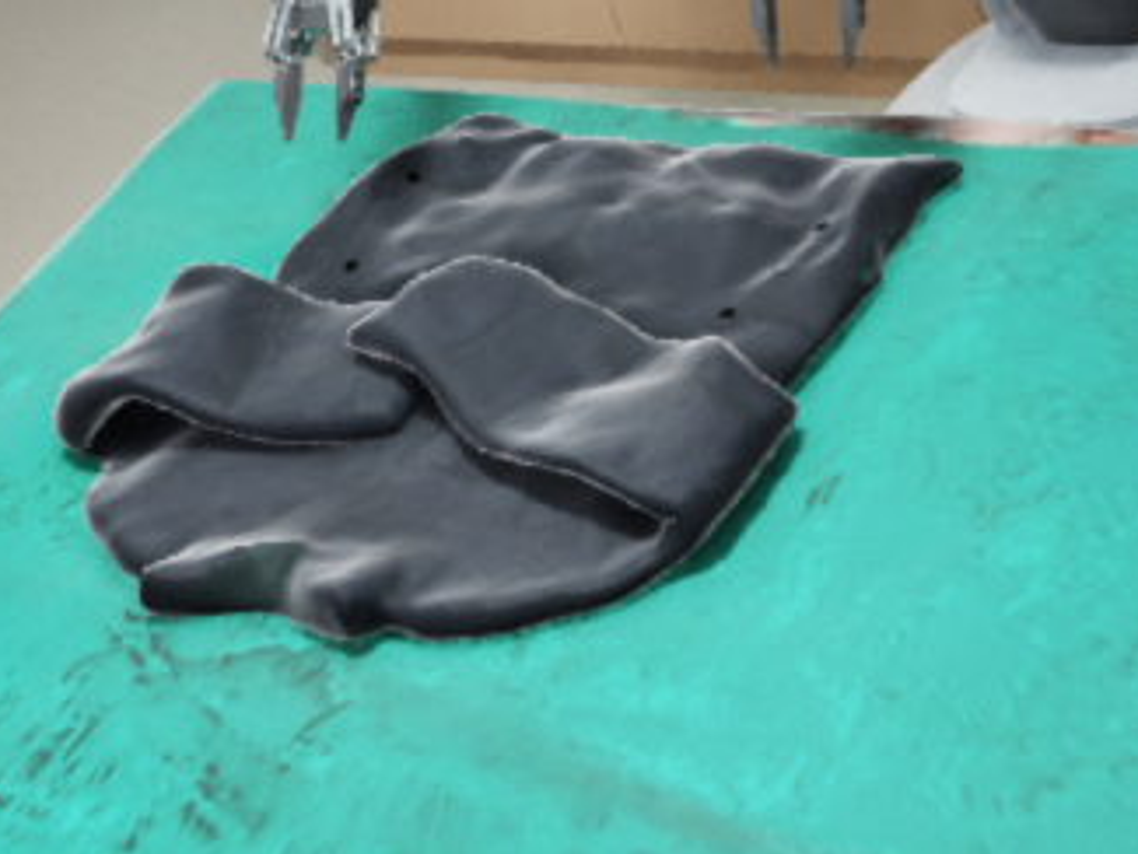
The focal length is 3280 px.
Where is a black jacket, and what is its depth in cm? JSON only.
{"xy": [572, 288], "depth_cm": 249.9}
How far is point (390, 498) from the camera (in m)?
2.40
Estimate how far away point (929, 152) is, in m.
2.57
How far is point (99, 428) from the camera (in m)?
2.61
